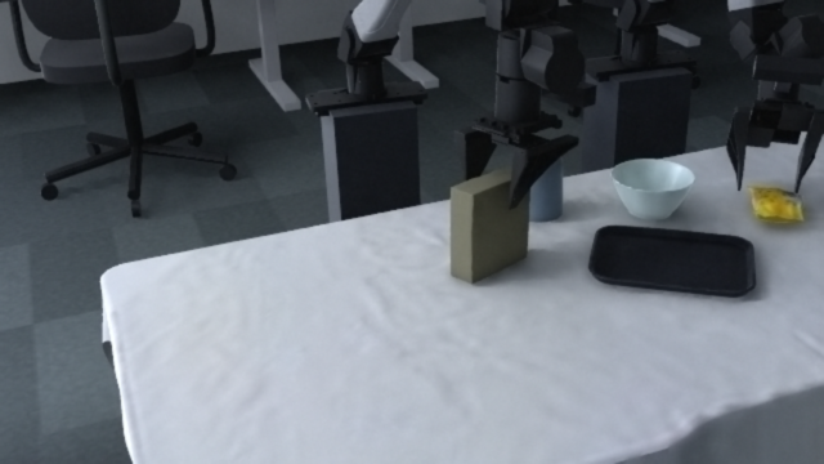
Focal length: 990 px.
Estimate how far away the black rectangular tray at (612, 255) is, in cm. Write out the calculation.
Real span ~ 20.7 cm
Edge pixels: (591, 252), (755, 268)
Span in pixels = sqrt((755 - 591)**2 + (268 - 252)**2) = 165 px
Depth = focal length * real span / span in pixels = 990 * 20.7 / 165 = 124.2 cm
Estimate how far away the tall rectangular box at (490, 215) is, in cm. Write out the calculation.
Real span ~ 13.3 cm
Edge pixels: (490, 172), (490, 275)
Span in pixels = 275 - 172 = 103 px
Depth = focal length * real span / span in pixels = 990 * 13.3 / 103 = 127.8 cm
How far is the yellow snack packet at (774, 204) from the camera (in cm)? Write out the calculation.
Real span ~ 7.1 cm
Edge pixels: (751, 201), (802, 208)
Span in pixels = sqrt((802 - 751)**2 + (208 - 201)**2) = 51 px
Depth = focal length * real span / span in pixels = 990 * 7.1 / 51 = 137.8 cm
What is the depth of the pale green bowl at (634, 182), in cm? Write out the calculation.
Real span ~ 9.9 cm
Edge pixels: (617, 189), (689, 189)
Span in pixels = 689 - 617 = 72 px
Depth = focal length * real span / span in pixels = 990 * 9.9 / 72 = 136.1 cm
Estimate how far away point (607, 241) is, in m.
1.352
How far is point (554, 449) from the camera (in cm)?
97.7
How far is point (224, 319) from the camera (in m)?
1.216
